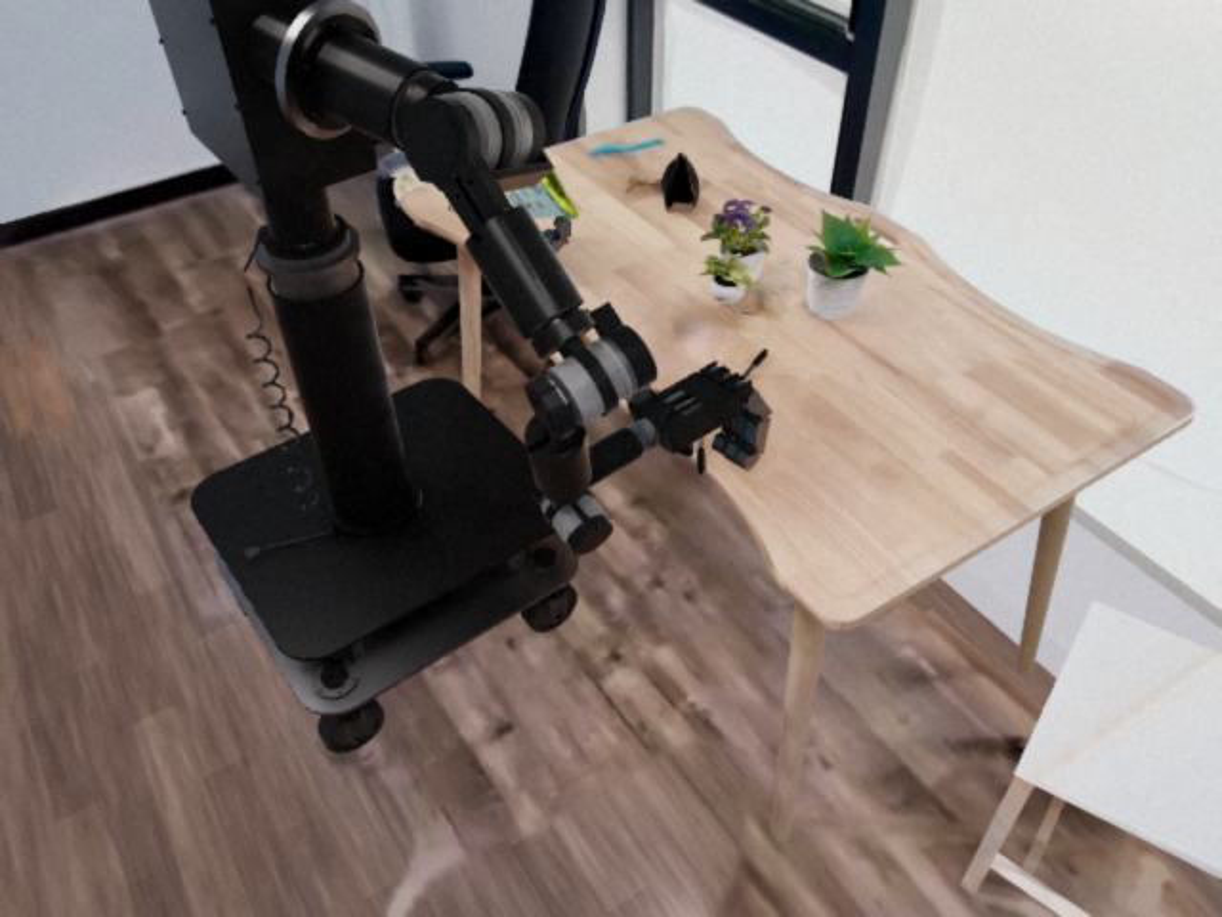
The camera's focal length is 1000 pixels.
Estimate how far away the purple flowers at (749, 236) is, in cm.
185.9
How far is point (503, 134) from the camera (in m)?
1.124
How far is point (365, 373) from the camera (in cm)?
170.4
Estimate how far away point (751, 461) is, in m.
1.477
